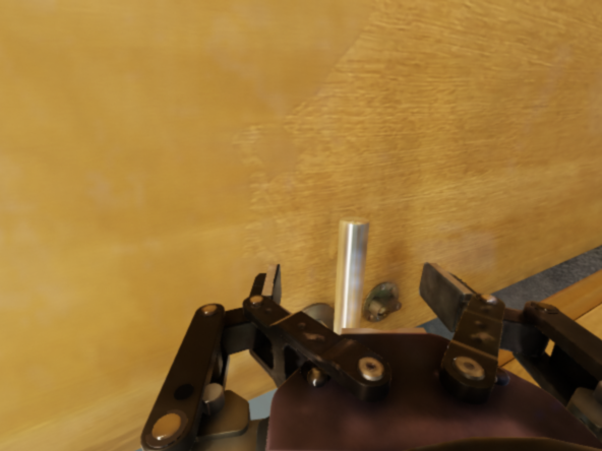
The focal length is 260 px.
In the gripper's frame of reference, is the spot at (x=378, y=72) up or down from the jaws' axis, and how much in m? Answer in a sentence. It's 0.127 m up.
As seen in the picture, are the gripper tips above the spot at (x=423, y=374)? Yes.
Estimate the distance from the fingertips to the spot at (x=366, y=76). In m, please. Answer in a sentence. Distance is 0.140 m.
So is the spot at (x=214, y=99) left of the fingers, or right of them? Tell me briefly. From what I can see, left.
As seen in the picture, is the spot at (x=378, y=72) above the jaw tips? Yes.
